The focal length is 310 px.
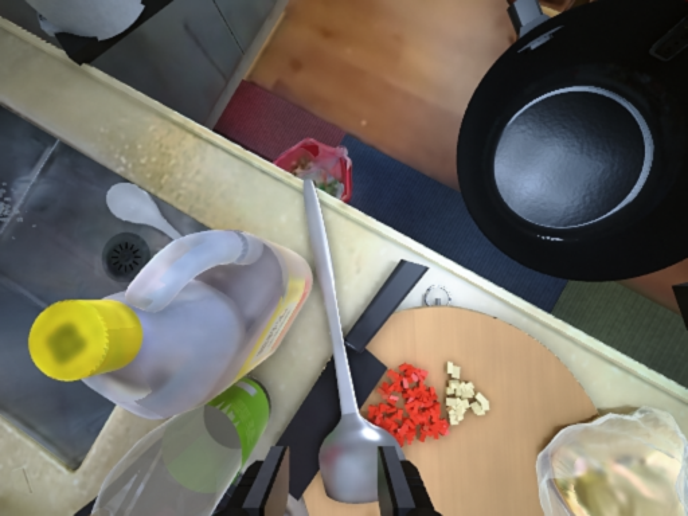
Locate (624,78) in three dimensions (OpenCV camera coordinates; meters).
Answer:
(0.325, -0.208, 0.359)

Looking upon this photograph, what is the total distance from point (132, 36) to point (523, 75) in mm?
979

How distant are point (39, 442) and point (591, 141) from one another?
79.4 cm

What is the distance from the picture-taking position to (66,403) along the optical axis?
0.475m

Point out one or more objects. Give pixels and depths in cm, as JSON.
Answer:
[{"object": "white rice paddle", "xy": [143, 210], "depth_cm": 65.5}, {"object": "large plastic oil jug", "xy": [234, 286], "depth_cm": 23.4}, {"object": "metal cooking utensil", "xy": [359, 446], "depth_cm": 31.3}, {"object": "chopped red chili", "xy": [407, 432], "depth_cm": 32.9}]

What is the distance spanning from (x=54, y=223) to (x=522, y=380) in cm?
91.9

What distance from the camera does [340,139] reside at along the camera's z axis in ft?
4.048

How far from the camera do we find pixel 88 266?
26.21 inches

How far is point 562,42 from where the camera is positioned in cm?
33.9

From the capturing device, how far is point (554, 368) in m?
0.330

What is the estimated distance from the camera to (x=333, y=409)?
0.344 meters

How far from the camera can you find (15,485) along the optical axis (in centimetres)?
39.1

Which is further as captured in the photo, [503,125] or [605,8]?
[503,125]

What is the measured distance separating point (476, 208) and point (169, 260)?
33.5 cm

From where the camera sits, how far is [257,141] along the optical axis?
1267 millimetres

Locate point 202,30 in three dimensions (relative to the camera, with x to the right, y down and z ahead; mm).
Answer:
(-458, -737, 1000)

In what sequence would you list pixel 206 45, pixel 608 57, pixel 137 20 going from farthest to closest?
pixel 206 45, pixel 137 20, pixel 608 57

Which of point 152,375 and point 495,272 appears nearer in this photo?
point 152,375
